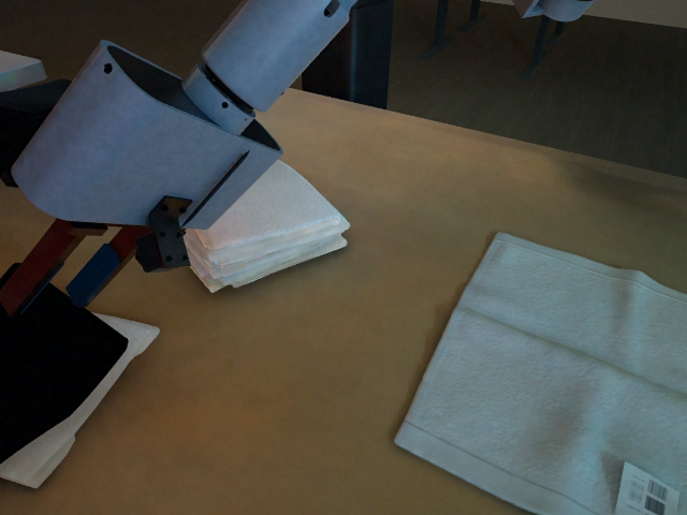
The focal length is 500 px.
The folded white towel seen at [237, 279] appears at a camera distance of 48cm.
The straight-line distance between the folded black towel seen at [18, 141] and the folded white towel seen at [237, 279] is 37cm.
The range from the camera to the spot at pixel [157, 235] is 32cm.
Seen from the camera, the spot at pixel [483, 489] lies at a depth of 34cm.
